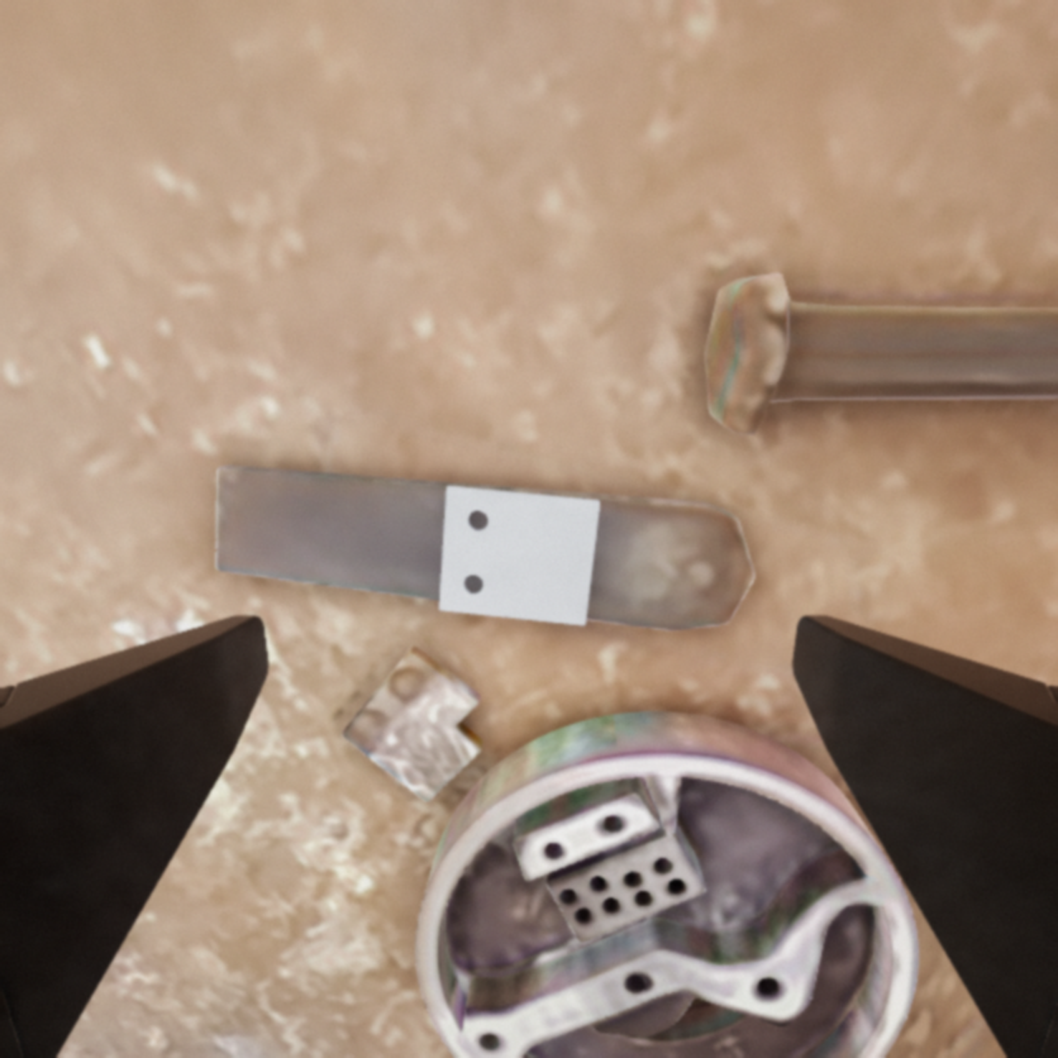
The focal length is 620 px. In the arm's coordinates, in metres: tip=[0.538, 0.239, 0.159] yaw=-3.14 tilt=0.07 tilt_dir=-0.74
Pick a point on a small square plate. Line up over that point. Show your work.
Small square plate: pixel (519, 548)
Going straight down, the gripper lands at: (543, 538)
Error right in the image ~ -0.007 m
Error up in the image ~ -0.003 m
Image right, in the arm's axes = (cos(yaw), sin(yaw)) = (cos(-3.14), sin(-3.14)) = (-1.000, -0.002)
Image up, in the arm's axes = (-sin(yaw), cos(yaw)) = (0.002, -1.000)
Move = error right * image right + error up * image up = -0.007 * (-1.000, -0.002) + (-0.003) * (0.002, -1.000) = (0.007, 0.003) m
Goal = tip + move = (0.538, 0.239) + (0.007, 0.003) = (0.545, 0.242) m
Distance to move = sqrt(0.007**2 + 0.003**2) = 0.008 m
Lined up before the move (within 0.02 m)? 0.008 < 0.02, so yes
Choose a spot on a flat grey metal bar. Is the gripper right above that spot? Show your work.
Flat grey metal bar: pixel (633, 556)
Going straight down, the gripper lands at: (543, 538)
Error right in the image ~ 0.025 m
Error up in the image ~ -0.006 m
Image right, in the arm's axes = (cos(yaw), sin(yaw)) = (cos(-3.14), sin(-3.14)) = (-1.000, -0.002)
Image up, in the arm's axes = (-sin(yaw), cos(yaw)) = (0.002, -1.000)
Move = error right * image right + error up * image up = 0.025 * (-1.000, -0.002) + (-0.006) * (0.002, -1.000) = (-0.025, 0.006) m
Goal = tip + move = (0.538, 0.239) + (-0.025, 0.006) = (0.513, 0.245) m
Distance to move = sqrt((-0.025)**2 + 0.006**2) = 0.026 m
Lined up (within 0.02 m)? 0.026 >= 0.02, so no
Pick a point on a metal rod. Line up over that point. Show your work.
Metal rod: pixel (781, 347)
Going straight down, the gripper lands at: (543, 538)
Error right in the image ~ 0.050 m
Error up in the image ~ 0.049 m
Image right, in the arm's axes = (cos(yaw), sin(yaw)) = (cos(-3.14), sin(-3.14)) = (-1.000, -0.002)
Image up, in the arm's axes = (-sin(yaw), cos(yaw)) = (0.002, -1.000)
Move = error right * image right + error up * image up = 0.050 * (-1.000, -0.002) + 0.049 * (0.002, -1.000) = (-0.050, -0.049) m
Goal = tip + move = (0.538, 0.239) + (-0.050, -0.049) = (0.488, 0.190) m
Distance to move = sqrt((-0.050)**2 + (-0.049)**2) = 0.070 m
Lined up before the move (within 0.02 m)? 0.070 >= 0.02, so no
